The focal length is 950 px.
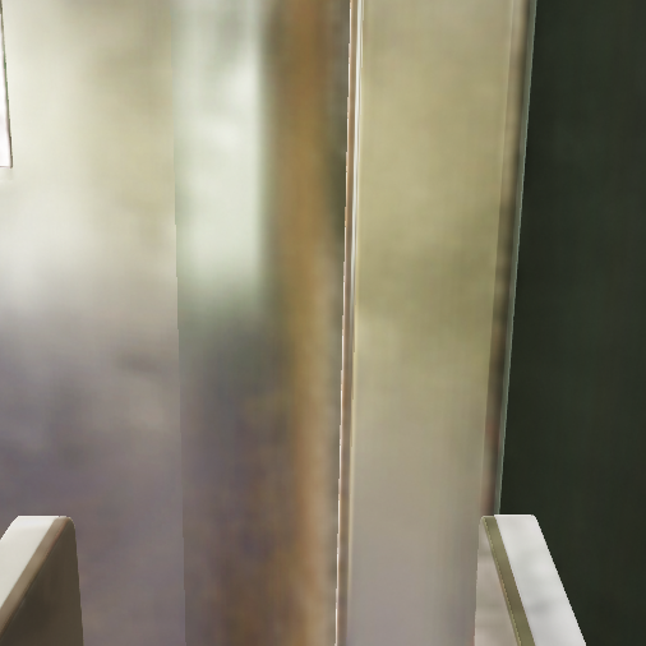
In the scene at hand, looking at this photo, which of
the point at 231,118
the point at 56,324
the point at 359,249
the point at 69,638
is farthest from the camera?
the point at 56,324

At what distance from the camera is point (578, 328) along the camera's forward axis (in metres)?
0.219

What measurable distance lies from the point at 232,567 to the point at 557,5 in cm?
14.8

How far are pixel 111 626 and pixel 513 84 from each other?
0.176 m

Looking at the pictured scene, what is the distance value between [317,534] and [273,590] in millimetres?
23

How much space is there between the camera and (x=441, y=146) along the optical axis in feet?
0.433

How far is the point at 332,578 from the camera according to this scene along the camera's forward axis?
0.204 meters

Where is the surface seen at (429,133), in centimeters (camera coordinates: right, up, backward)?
(1.5, 2.6, -13.2)

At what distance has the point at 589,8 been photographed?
202mm

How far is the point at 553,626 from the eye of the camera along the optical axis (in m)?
0.095

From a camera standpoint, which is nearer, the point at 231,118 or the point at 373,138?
the point at 373,138

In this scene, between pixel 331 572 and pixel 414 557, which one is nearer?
pixel 414 557

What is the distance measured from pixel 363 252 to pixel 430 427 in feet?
0.094

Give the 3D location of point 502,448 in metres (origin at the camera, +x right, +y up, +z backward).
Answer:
(0.028, -0.020, -0.150)

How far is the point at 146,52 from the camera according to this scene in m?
0.194

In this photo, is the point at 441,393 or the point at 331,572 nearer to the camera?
the point at 441,393

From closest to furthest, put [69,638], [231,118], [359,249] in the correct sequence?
[69,638], [359,249], [231,118]

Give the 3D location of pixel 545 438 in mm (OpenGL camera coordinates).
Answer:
(55, -28, -236)

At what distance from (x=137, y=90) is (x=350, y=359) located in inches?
3.41

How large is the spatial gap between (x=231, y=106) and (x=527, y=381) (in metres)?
0.103

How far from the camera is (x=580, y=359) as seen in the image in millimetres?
220

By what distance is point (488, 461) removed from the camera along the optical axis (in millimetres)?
145

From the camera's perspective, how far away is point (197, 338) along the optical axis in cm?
21.1
